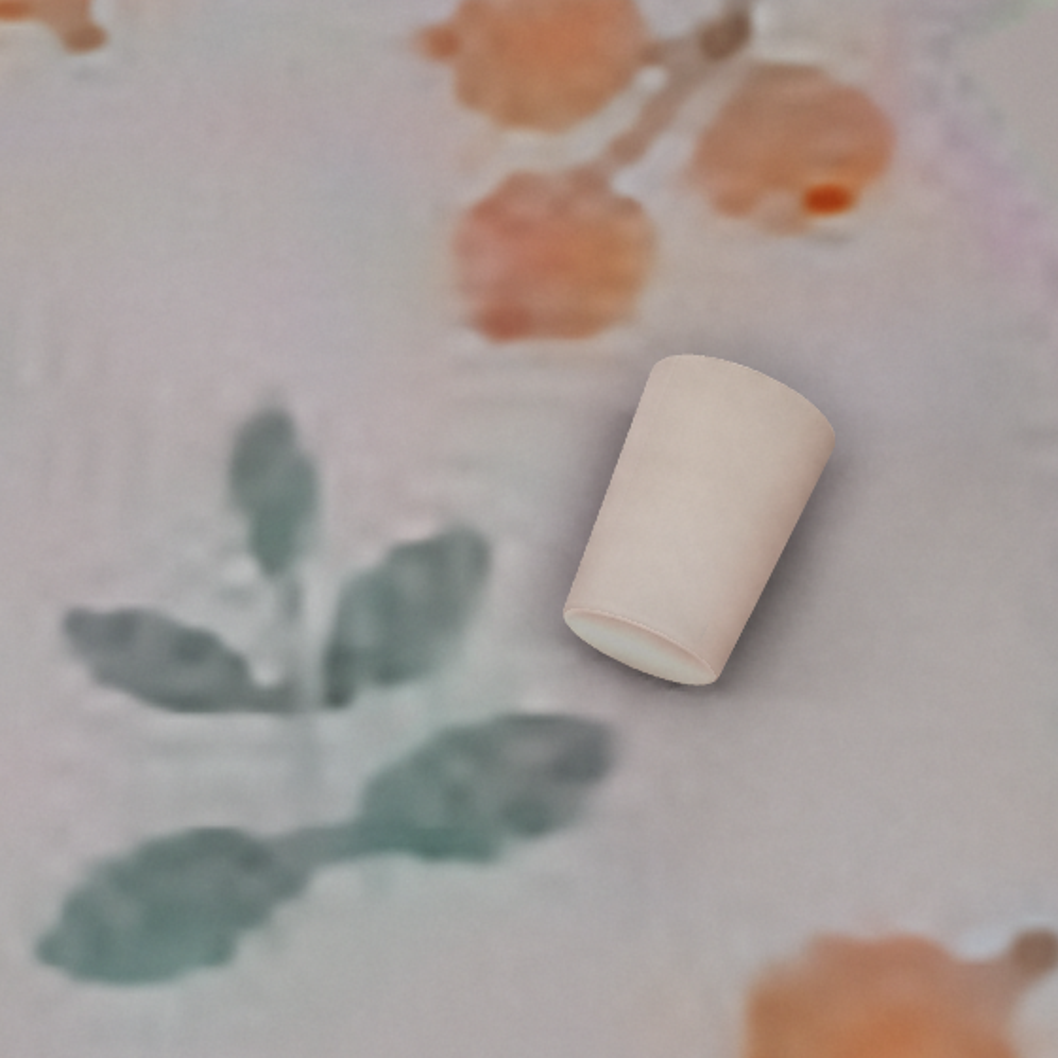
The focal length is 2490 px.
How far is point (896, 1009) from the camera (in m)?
0.232
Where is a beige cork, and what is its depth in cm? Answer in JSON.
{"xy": [705, 531], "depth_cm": 23.0}
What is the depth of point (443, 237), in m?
0.265
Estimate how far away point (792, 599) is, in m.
0.248
